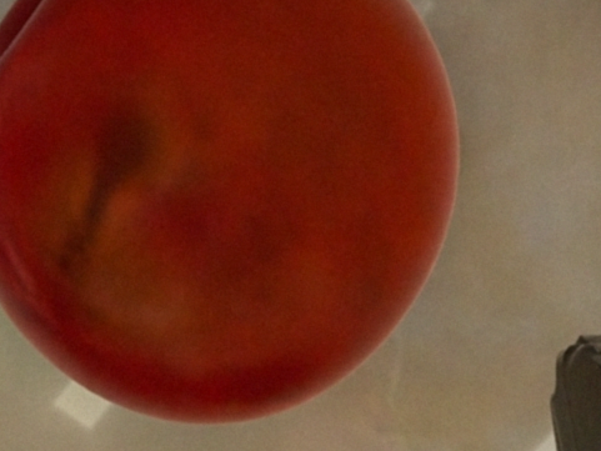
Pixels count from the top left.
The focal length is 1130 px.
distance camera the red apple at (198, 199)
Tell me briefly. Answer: 0.137 metres from the camera.
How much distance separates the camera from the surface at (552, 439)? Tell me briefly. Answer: Estimated at 0.231 metres.
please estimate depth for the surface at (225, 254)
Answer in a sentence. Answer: The camera is 0.139 metres from the surface at (225, 254).
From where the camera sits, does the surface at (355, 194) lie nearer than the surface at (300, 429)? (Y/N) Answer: Y.
